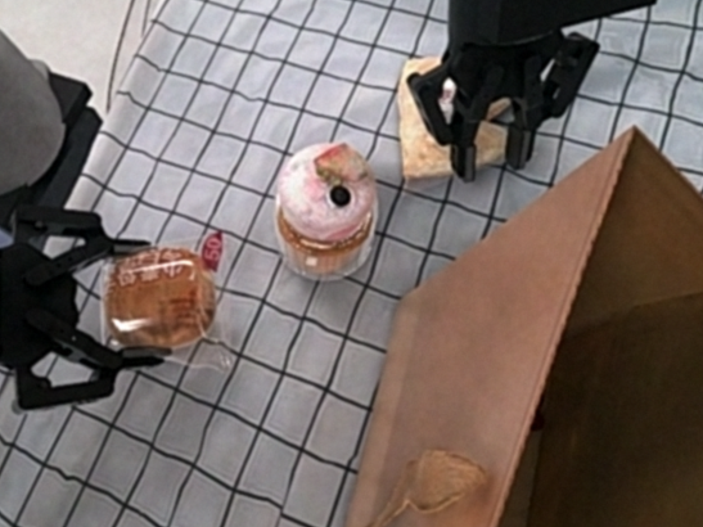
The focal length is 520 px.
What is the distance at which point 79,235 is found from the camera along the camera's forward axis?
1.160 ft

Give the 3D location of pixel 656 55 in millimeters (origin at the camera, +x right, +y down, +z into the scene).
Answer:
(263, -191, 540)

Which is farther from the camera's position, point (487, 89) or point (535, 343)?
point (487, 89)

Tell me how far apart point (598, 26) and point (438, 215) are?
246 millimetres

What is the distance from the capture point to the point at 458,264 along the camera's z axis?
1.138 ft

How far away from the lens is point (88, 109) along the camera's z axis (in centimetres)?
49.6

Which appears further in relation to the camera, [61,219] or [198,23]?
[198,23]

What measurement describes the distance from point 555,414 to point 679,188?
0.25 meters

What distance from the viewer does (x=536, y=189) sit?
1.640 ft

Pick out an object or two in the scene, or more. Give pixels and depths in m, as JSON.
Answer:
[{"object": "pink dessert", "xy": [336, 179], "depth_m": 0.367}, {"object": "bread snack", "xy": [154, 289], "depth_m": 0.344}]

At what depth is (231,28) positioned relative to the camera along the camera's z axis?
533 mm

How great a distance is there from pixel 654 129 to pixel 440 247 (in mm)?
215

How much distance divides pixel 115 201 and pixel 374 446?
1.036 feet

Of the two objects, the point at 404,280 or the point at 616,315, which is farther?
the point at 404,280

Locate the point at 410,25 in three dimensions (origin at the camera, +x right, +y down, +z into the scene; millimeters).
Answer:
(52, -242, 543)

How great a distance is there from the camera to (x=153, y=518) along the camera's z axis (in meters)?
0.39

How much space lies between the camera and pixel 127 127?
0.49m

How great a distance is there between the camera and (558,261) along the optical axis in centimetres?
22.0
